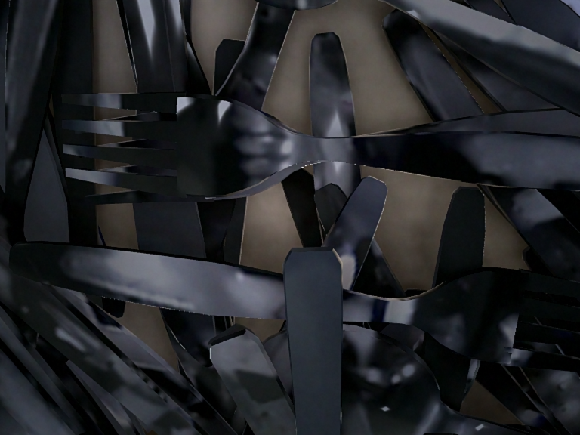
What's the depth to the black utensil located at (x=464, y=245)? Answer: About 17.2 centimetres.
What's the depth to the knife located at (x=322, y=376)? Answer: About 16.2 centimetres.
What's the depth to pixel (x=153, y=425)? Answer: About 17.8 centimetres.
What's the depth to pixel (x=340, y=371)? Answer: About 16.1 centimetres.
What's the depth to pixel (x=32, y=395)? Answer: About 17.3 centimetres.
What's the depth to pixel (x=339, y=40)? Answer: About 18.5 centimetres.
